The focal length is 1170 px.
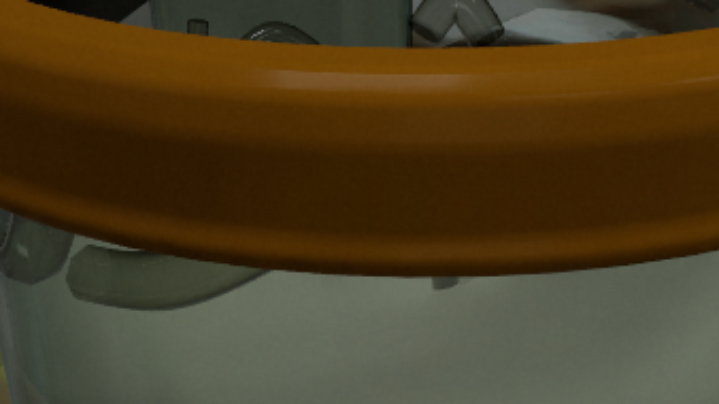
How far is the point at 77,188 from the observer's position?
0.054 metres

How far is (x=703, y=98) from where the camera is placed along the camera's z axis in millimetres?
49

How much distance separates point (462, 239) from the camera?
0.164 feet

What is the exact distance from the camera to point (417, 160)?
0.159ft

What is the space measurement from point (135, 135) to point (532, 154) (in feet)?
0.056

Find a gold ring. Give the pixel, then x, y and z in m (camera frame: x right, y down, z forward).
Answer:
(145,101), at (-0.009, -0.004, 0.051)

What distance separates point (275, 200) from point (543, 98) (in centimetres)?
1.2

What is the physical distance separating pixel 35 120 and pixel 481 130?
2.1 centimetres

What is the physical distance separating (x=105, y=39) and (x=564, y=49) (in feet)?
0.067

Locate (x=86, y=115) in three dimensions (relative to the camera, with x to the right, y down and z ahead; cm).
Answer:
(-1.2, -0.4, 5.2)

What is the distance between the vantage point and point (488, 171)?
49 millimetres

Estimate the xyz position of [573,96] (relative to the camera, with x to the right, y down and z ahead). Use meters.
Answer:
(0.009, -0.004, 0.048)

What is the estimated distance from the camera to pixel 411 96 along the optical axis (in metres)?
0.048

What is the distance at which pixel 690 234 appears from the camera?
0.167 feet

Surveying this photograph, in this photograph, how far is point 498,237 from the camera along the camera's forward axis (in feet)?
0.164
